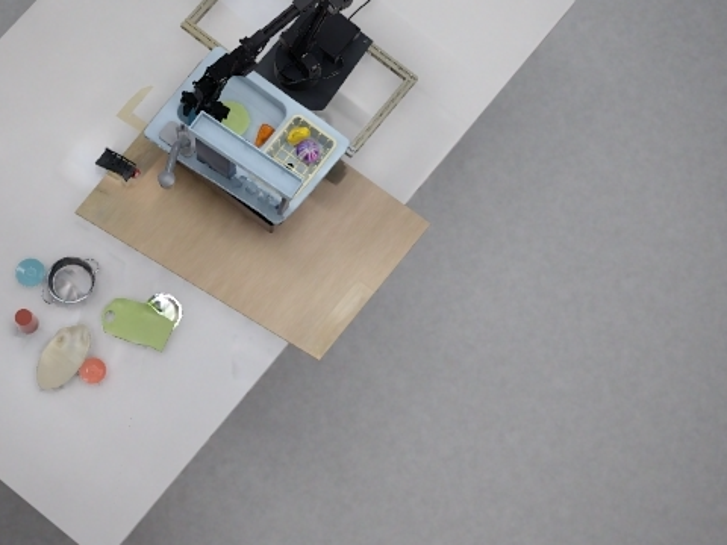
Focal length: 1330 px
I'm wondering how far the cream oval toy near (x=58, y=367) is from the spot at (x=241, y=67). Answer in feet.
around 2.3 ft
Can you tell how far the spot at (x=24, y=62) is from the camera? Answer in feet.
around 9.3 ft
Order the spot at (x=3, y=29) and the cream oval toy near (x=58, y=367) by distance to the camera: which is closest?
the cream oval toy near (x=58, y=367)
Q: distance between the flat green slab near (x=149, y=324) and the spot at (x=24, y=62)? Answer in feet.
around 2.1 ft
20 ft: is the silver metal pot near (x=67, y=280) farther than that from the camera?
nope
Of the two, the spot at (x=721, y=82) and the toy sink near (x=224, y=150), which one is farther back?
the spot at (x=721, y=82)
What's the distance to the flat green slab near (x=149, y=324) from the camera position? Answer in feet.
around 8.9 ft
